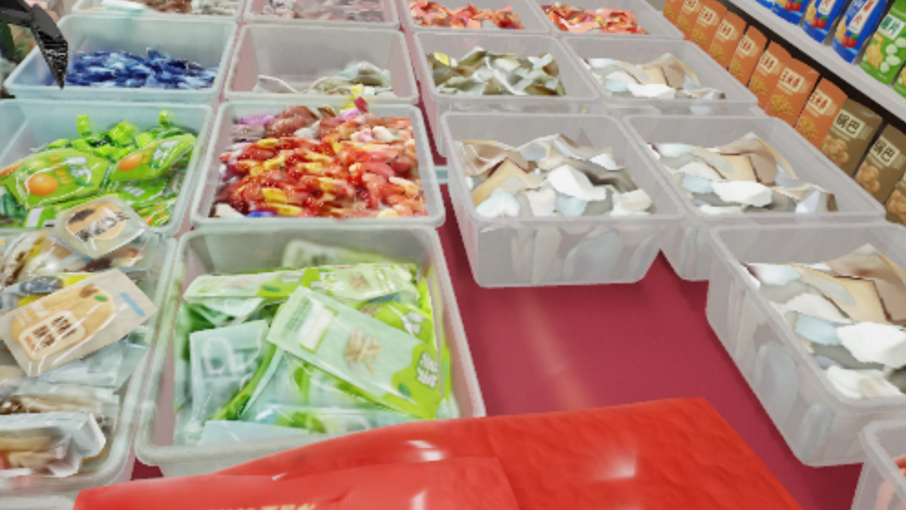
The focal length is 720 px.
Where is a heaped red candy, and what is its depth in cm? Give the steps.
Location: (315, 203)
Edges: (284, 194), (356, 194)
Apparent size = 356 - 284 = 72 px
Real size: about 8.5 cm
Depth = focal length * real size / apparent size = 720 * 8.5 / 72 = 85.0 cm
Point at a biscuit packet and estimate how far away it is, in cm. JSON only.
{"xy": [13, 298], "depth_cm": 64.6}
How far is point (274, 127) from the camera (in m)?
1.028
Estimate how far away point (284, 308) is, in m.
0.712
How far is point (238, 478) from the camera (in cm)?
49.9
